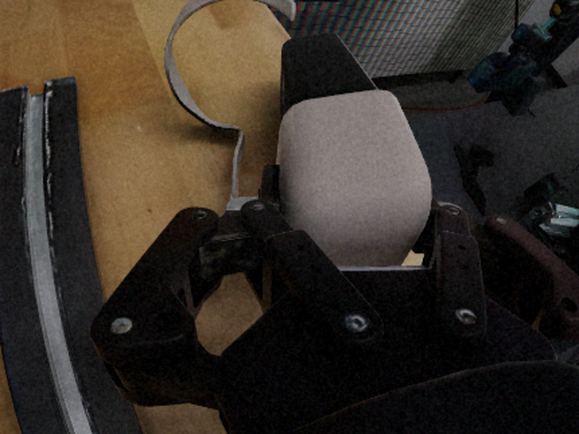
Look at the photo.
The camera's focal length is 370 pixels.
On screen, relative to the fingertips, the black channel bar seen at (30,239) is lower.
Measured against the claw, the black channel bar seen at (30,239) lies left.
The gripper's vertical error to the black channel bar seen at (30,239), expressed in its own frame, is 3.7 centimetres down.
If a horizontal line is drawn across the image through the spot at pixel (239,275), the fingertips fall above it.
